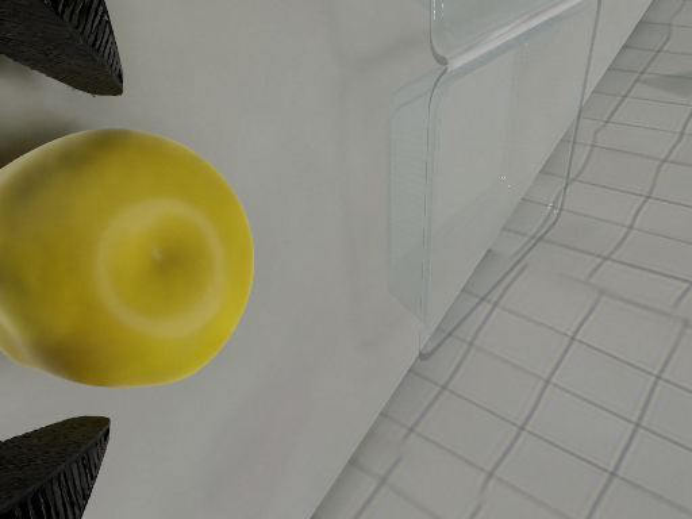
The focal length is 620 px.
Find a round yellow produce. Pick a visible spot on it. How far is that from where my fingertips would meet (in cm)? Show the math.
Where the fingertips would meet: pixel (132, 257), depth ≈ 20.0 cm
Round yellow produce: pixel (100, 287), depth ≈ 15.0 cm
Ahead = object depth - fingertip depth = 15.0 - 20.0 = -5.0 cm
Right of the fingertips ≈ 0.9 cm
Down from the fingertips ≈ 0.8 cm
Straight-line distance = sqrt(ahead^2 + right^2 + down^2) = sqrt((-5.0)^2 + 0.9^2 + 0.8^2) = 5.1 cm
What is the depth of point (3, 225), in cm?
15.0
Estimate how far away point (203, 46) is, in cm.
24.1
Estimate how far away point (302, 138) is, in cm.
30.2
